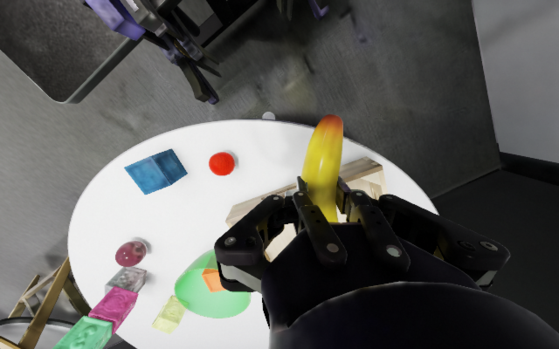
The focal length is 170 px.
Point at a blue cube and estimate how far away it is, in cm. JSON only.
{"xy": [149, 174], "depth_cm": 27.1}
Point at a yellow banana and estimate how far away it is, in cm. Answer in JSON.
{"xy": [322, 144], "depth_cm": 13.6}
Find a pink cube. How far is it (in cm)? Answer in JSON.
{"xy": [111, 304], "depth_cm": 34.2}
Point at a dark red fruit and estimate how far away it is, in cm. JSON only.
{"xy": [127, 255], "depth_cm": 34.7}
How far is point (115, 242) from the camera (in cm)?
39.3
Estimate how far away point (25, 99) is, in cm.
96.7
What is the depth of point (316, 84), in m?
0.91
